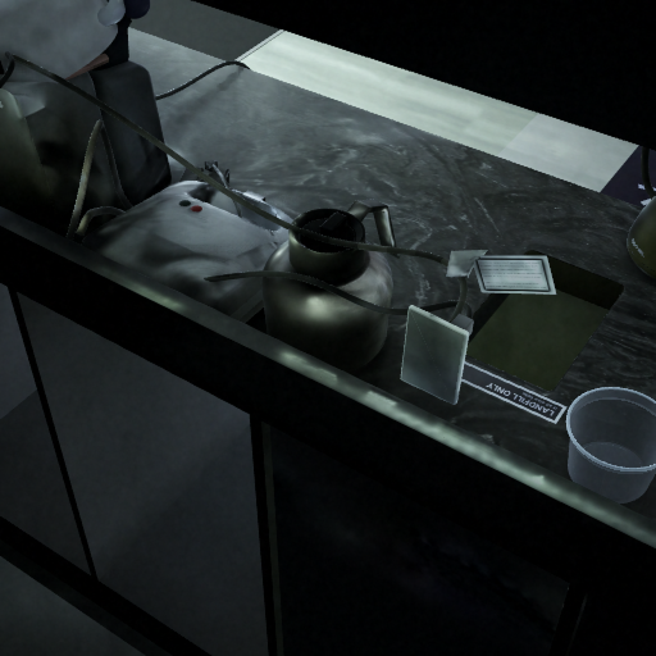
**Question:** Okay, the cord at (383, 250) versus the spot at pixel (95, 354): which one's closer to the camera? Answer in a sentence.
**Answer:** Looking at the cord at (383, 250) and the spot at pixel (95, 354), the camera sits closer to the cord at (383, 250).

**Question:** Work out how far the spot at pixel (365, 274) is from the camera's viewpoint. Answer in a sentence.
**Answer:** Measured from the camera, the spot at pixel (365, 274) is 1.2 m away.

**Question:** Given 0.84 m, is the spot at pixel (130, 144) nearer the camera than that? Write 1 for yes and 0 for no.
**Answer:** 0

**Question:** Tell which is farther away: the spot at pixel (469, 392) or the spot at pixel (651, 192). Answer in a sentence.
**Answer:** Looking at the spot at pixel (469, 392) and the spot at pixel (651, 192), the one further back is the spot at pixel (651, 192).

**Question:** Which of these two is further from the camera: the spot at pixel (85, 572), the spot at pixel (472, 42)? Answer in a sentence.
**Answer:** In terms of distance to the camera, between the spot at pixel (85, 572) and the spot at pixel (472, 42) the larger belongs to the spot at pixel (85, 572).

